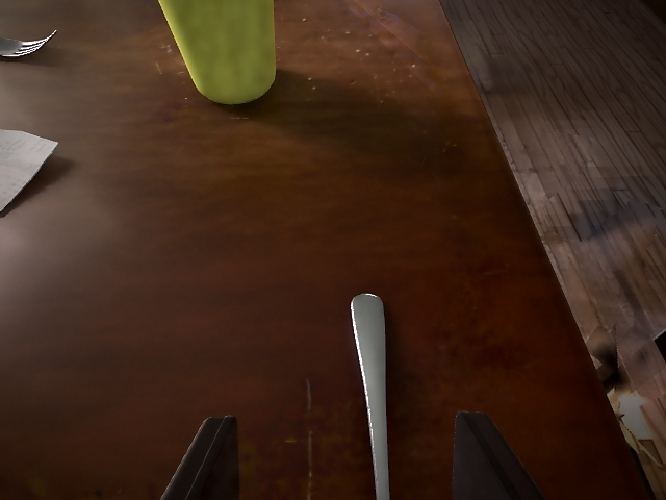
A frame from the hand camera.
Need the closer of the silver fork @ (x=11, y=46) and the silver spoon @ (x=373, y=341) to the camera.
Of the silver fork @ (x=11, y=46) and the silver spoon @ (x=373, y=341), the shallower in depth is the silver spoon.
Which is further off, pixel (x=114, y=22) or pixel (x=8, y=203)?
Given pixel (x=114, y=22) and pixel (x=8, y=203), the farther one from the lens is pixel (x=114, y=22).
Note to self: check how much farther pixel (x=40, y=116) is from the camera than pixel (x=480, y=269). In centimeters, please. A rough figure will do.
The depth of pixel (x=40, y=116) exceeds that of pixel (x=480, y=269) by 7 cm.
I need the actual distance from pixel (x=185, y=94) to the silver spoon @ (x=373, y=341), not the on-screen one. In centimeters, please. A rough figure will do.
The 3D distance between pixel (x=185, y=94) and the silver spoon @ (x=373, y=341) comes to 24 cm.
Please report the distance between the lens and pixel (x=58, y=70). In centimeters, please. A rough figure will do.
The image puts pixel (x=58, y=70) at a depth of 33 cm.
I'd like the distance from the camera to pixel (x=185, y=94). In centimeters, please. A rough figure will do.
Measured from the camera, pixel (x=185, y=94) is 31 cm away.
